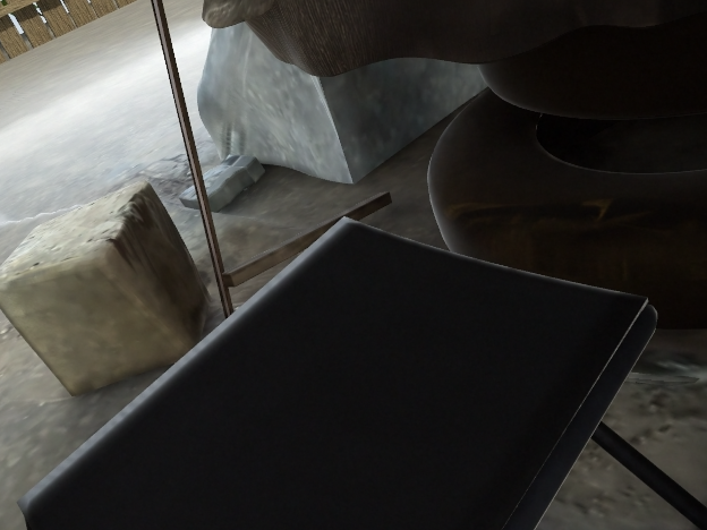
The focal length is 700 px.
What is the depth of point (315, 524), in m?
0.275
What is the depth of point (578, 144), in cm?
88.9
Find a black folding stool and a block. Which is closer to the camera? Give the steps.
Black folding stool: pixel (414, 492), depth: about 27.1 cm
Block: pixel (133, 289), depth: about 72.8 cm
Comparison: 27.1 < 72.8
Closer to the camera: black folding stool
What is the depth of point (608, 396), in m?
0.284
